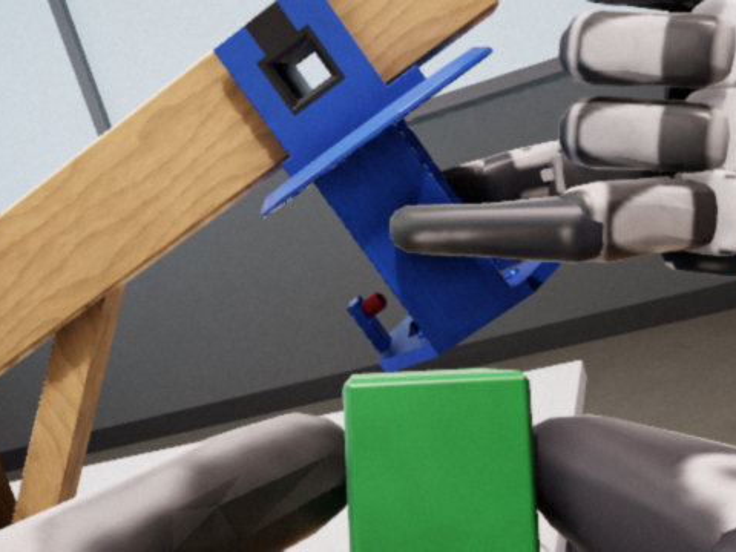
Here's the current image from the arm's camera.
Operator: In terms of distance from the camera, does the spot at pixel (69,454) exceed the spot at pixel (624,13)?
Robot: Yes
Operator: Compute the depth of the bracket at (376,144) in camera coordinates.
Robot: ~21.6 centimeters
Operator: Depth estimate for the spot at pixel (454,514), please.
Robot: ~8.5 centimeters
Operator: distance camera the spot at pixel (443,468)
Robot: ~8.6 centimeters
Operator: Estimate, in the real 3D scene, the distance from the spot at pixel (69,454) to the bracket at (376,144).
Robot: ~12.8 centimeters
